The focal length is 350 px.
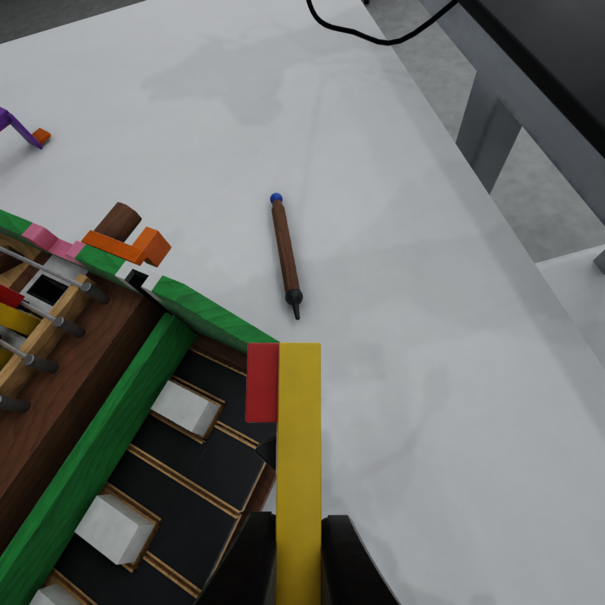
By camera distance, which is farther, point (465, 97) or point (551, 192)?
point (465, 97)

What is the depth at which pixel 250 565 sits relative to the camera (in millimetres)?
53

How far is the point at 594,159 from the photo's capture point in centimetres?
21.9

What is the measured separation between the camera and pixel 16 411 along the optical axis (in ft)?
0.441

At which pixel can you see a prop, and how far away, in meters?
(292, 289), 0.250 meters

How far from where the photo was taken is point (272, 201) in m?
0.296

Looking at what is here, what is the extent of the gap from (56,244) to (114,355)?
67 mm

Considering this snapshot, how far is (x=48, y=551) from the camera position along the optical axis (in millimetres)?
131

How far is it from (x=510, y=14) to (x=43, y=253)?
347 millimetres

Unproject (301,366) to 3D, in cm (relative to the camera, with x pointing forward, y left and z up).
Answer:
(6.5, 0.0, -1.2)

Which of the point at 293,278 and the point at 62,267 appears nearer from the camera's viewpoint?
the point at 62,267

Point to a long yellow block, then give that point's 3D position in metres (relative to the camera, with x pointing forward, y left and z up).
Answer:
(285, 397), at (0.064, 0.003, -0.018)

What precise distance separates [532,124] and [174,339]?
0.294m

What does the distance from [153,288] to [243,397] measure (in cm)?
6.2

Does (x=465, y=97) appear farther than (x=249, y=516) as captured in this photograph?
Yes

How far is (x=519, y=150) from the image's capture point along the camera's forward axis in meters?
1.240

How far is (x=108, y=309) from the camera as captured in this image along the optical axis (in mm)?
153

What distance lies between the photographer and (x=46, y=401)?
0.138m

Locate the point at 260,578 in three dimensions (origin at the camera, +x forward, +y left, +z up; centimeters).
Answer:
(5.1, 0.6, -4.0)
